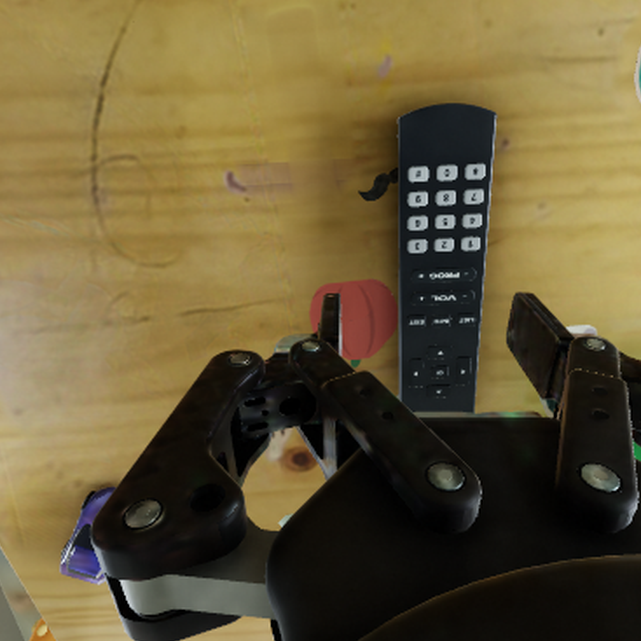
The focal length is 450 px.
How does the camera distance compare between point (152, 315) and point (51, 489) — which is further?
point (51, 489)

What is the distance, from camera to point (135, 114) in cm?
18.4

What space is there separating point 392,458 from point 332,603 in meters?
0.024

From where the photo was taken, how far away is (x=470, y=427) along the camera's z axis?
3.70 inches

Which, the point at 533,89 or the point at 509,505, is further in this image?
the point at 533,89

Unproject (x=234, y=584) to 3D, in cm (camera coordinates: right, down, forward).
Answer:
(-1.3, 4.2, 7.4)

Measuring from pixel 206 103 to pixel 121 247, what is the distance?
0.245 ft

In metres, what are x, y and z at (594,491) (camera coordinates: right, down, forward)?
(0.045, 0.027, 0.069)

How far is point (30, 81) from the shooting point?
0.181 meters

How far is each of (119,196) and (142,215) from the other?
0.038 ft

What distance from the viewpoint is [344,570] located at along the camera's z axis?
6.7cm

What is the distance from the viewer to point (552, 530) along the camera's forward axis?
71 millimetres

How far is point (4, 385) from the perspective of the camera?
0.250 m

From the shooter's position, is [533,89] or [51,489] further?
[51,489]

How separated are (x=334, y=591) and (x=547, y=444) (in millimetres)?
52

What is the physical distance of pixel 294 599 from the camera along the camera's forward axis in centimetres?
6.6

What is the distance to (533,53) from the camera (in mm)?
162
